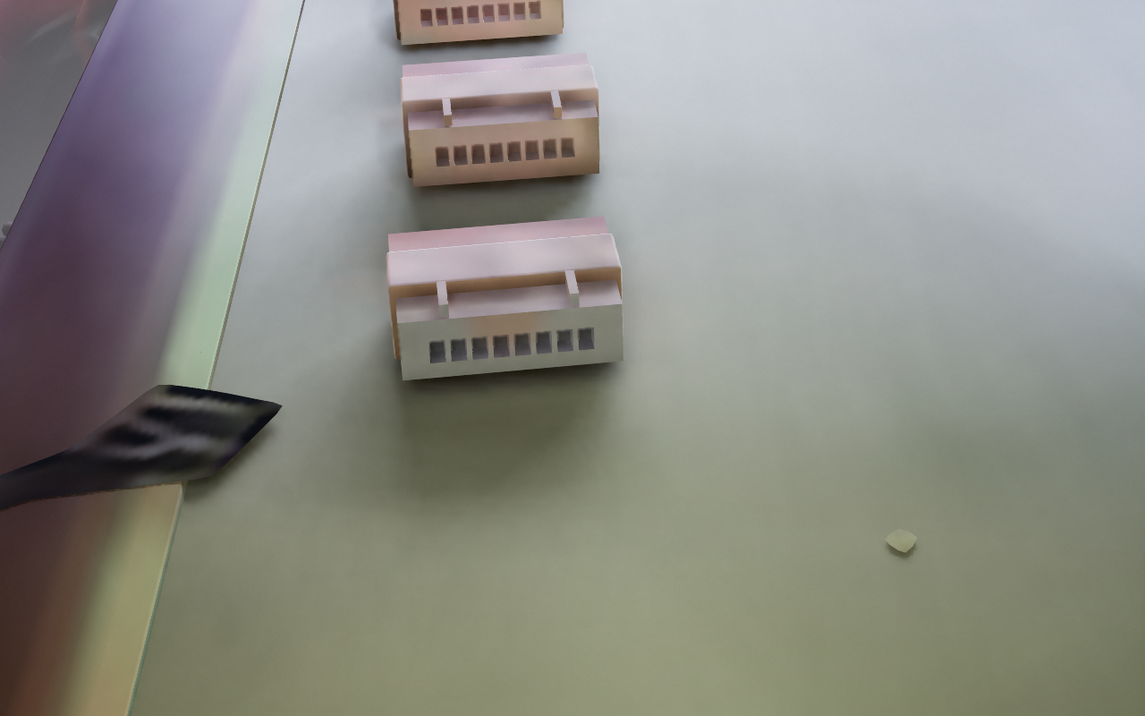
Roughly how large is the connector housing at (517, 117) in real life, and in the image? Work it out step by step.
True size ≈ 3.0 cm
Edges: (403, 126), (599, 112)
Size in the image = √((599 − 403)² + (126 − 112)²) = 196 px
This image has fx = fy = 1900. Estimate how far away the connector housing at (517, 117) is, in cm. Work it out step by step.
Depth = focal length × true size ÷ size in the image = 1900 × 3.0 ÷ 196 = 29.1 cm
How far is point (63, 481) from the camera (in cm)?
23.6
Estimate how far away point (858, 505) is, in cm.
22.9
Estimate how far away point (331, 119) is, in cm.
32.2
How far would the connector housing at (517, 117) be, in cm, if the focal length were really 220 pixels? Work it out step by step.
Depth = focal length × true size ÷ size in the image = 220 × 3.0 ÷ 196 = 3.4 cm
